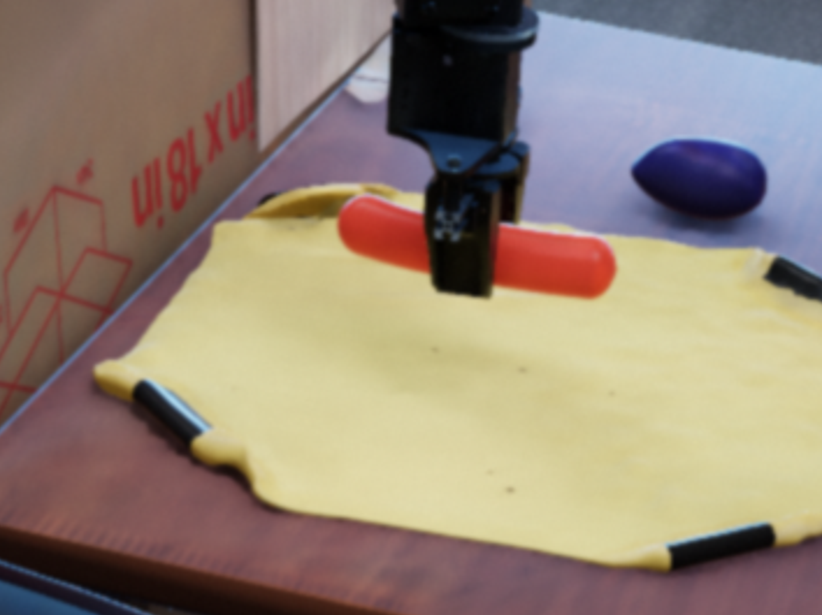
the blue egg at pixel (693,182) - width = 0.04 m
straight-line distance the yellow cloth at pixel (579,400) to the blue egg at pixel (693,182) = 0.20 m
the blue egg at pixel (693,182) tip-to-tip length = 0.06 m
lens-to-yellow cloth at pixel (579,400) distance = 1.24 m
